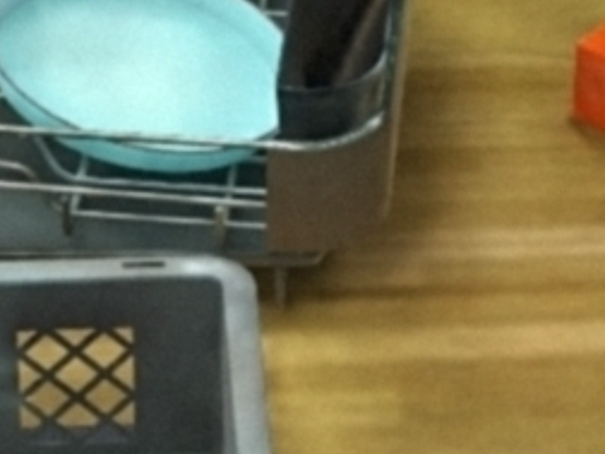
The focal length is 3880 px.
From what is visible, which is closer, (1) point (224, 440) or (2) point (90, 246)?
(1) point (224, 440)

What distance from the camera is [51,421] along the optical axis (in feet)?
6.634

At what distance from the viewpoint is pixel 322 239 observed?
82.61 inches

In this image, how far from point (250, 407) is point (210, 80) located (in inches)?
14.47

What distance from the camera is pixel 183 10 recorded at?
2263 millimetres

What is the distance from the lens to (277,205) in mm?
2083

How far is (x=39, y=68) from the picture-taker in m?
2.184

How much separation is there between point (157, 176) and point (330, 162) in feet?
0.507

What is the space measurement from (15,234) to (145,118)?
3.84 inches

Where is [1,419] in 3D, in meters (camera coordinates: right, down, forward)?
(-0.156, 0.100, 2.019)

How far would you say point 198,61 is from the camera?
2226mm

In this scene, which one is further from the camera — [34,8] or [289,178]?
[34,8]

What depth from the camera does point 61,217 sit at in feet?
7.095

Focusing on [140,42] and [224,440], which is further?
[140,42]

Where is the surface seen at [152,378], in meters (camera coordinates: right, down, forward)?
(-0.078, 0.078, 2.011)

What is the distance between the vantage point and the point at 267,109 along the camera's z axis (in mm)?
2205

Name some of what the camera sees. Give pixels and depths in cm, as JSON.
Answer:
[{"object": "cutlery caddy", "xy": [318, 63], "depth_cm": 216.5}]

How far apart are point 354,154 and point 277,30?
0.183 m
